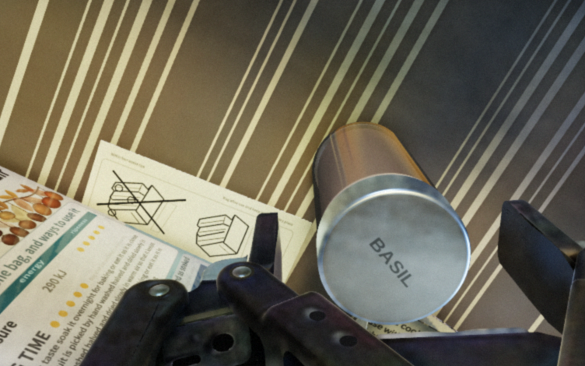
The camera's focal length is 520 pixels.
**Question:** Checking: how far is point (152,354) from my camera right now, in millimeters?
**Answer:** 99 millimeters

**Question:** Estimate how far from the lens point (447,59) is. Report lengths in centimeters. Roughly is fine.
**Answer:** 22 centimeters

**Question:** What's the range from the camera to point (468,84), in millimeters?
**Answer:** 225 millimeters

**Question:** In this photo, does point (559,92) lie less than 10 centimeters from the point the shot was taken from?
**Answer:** No

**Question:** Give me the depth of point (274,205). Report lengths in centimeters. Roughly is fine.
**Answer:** 24 centimeters

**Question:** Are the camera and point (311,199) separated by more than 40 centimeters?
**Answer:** No

